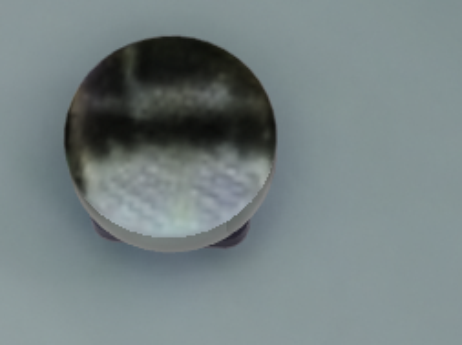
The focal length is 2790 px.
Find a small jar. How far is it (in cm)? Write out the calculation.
Location: (190, 172)
Edges: (170, 35), (170, 251)
Apparent size = 251 - 35 = 216 px
True size: about 6.4 cm
Depth = focal length * true size / apparent size = 2790 * 6.4 / 216 = 82.7 cm
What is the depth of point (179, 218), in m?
0.80
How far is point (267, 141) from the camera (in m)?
0.80
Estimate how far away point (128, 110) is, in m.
0.81
